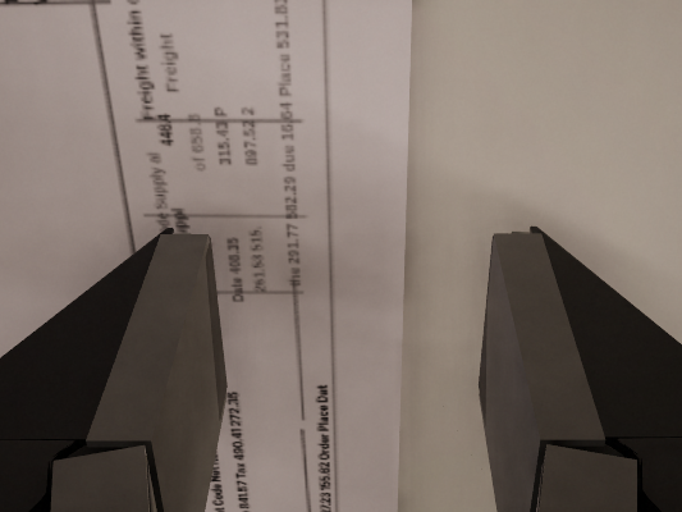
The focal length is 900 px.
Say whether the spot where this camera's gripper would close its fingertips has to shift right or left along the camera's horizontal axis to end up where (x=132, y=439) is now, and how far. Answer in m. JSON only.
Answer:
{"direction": "left", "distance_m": 0.021}

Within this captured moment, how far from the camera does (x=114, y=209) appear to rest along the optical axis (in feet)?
0.437

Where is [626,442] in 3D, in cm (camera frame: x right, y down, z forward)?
(2.6, 1.7, 8.2)

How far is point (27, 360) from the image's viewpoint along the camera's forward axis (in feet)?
0.308

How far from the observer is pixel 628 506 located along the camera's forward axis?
0.247 ft

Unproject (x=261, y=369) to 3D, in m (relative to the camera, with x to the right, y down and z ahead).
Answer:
(-0.013, 0.019, 0.149)

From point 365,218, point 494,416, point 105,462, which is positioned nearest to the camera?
point 105,462

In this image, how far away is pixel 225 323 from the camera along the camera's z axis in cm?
14.4

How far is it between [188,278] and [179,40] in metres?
0.034

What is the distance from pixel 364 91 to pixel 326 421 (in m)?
0.061

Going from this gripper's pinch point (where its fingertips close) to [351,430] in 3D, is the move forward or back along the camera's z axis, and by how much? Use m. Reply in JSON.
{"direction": "forward", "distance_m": 0.036}

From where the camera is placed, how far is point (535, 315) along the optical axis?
98 mm

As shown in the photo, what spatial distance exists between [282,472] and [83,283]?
1.98 inches

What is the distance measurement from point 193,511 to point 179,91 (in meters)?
0.055

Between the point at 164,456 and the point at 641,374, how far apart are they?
1.90 inches

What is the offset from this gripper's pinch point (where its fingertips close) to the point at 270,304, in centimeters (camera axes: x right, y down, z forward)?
(-1.3, -0.1, 2.1)

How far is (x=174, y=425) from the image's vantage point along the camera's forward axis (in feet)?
0.305

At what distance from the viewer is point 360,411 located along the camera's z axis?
15.4 centimetres

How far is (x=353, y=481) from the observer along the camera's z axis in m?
0.163

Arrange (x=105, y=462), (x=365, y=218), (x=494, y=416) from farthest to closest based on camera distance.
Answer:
(x=365, y=218) > (x=494, y=416) > (x=105, y=462)

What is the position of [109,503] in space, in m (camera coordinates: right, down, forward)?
(-0.020, 0.021, 0.077)

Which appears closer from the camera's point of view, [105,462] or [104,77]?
[105,462]

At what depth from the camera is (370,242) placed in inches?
5.32

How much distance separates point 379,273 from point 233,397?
0.115ft

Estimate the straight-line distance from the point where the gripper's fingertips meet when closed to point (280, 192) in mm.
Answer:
23

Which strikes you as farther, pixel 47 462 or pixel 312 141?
pixel 312 141

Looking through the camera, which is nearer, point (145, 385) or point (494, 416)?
point (145, 385)
